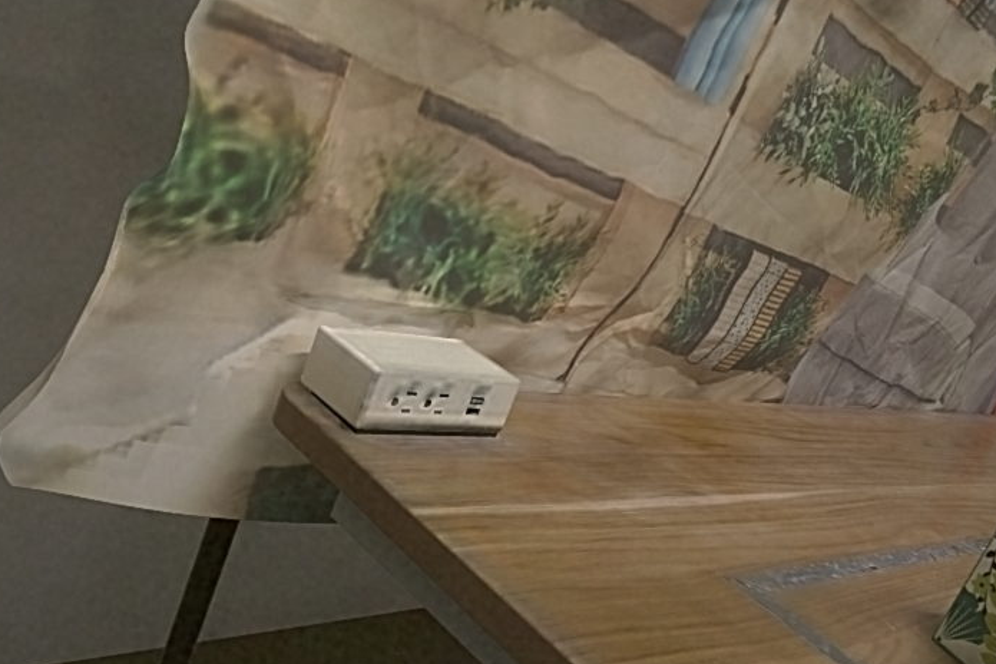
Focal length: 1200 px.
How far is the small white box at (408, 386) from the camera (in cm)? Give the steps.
True size ≈ 15.4 cm
Edges: (301, 375), (514, 397)
Size in the image = √((514 - 301)² + (397 - 375)²) = 214 px
Depth = focal length × true size / size in the image = 1200 × 15.4 / 214 = 86.4 cm
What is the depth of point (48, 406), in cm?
76.7
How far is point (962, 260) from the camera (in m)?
1.414
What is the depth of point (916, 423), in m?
1.471
